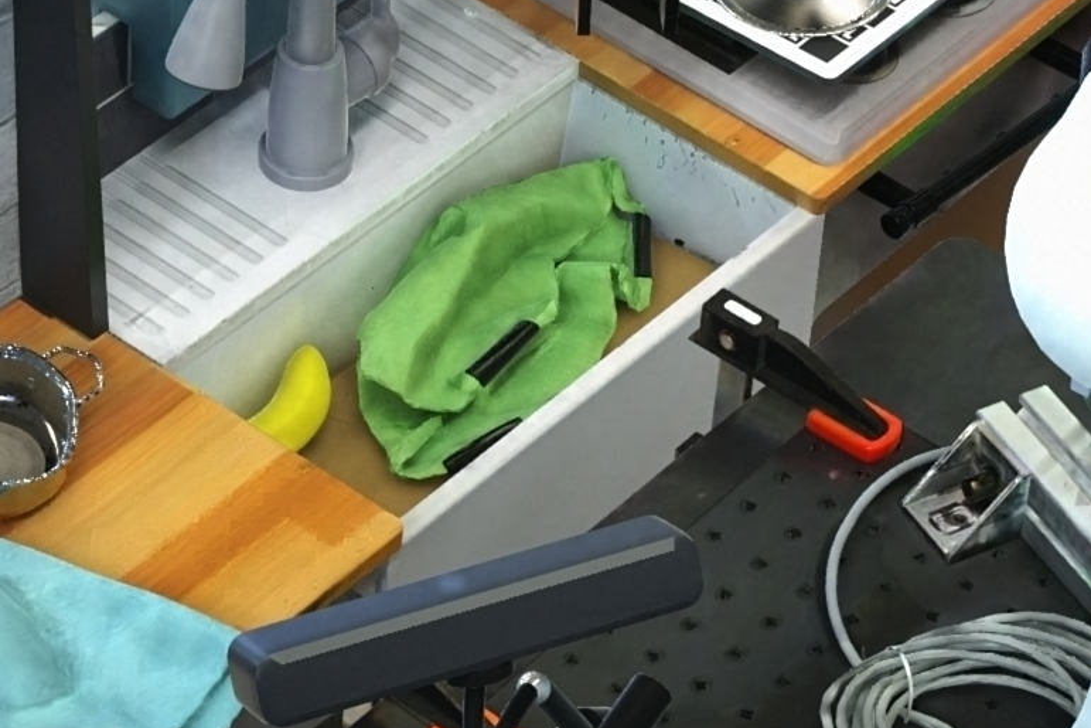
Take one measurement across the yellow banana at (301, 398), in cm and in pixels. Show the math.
True size ≈ 2.8 cm
Endpoints: (280, 384), (325, 415)
Size in pixels = sqrt((325 - 280)^2 + (415 - 384)^2) = 55 px
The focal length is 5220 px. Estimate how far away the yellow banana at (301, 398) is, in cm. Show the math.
Depth = focal length * true size / size in pixels = 5220 * 2.8 / 55 = 265.7 cm
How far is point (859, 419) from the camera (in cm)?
236.5
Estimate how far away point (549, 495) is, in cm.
262.6
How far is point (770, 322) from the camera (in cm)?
237.5
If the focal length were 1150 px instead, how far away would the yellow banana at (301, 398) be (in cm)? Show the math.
Depth = focal length * true size / size in pixels = 1150 * 2.8 / 55 = 58.5 cm
